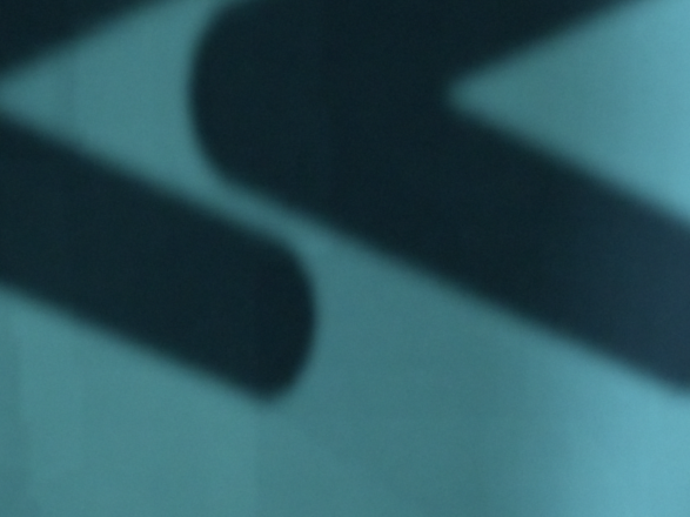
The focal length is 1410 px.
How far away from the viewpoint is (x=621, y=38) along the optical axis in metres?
0.077

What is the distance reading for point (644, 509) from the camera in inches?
3.50

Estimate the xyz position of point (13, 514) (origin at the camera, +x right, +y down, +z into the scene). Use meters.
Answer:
(-0.020, 0.016, 0.085)

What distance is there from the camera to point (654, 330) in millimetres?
84

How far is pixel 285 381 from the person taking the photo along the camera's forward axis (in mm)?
83

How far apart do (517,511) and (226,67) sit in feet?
0.110

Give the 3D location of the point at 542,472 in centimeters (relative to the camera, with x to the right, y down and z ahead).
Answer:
(1.2, 1.3, 8.7)

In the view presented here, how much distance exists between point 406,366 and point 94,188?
0.021 metres

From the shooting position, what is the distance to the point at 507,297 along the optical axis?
0.082 meters

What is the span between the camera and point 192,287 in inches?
3.16

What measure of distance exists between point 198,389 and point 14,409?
0.43 inches

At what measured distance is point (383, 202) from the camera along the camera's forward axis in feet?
0.260

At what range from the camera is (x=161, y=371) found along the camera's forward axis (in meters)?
0.082

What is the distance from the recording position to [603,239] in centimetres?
8.2

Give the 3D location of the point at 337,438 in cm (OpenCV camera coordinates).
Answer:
(0.0, 1.1, 8.5)

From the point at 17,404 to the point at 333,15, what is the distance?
2.9 cm

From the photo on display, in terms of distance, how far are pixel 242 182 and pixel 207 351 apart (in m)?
0.011
